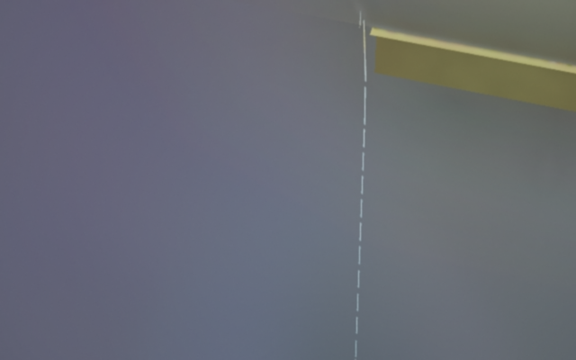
(1) Find the depth of pixel 574,103. (Unit: metres)
Solution: 0.671
(2) Find the depth of pixel 485,74. (Unit: metres)
Solution: 0.676
(3) Find the depth of pixel 381,51. (Unit: metres)
Solution: 0.686
(4) Find the depth of pixel 432,71. (Unit: metres)
Solution: 0.685
(5) Find the depth of pixel 568,78. (Unit: metres)
Solution: 0.662
(6) Find the depth of pixel 550,103. (Unit: metres)
Solution: 0.676
(7) Taking 0.4m as the threshold, is pixel 400,65 beyond it from the camera?
Solution: yes
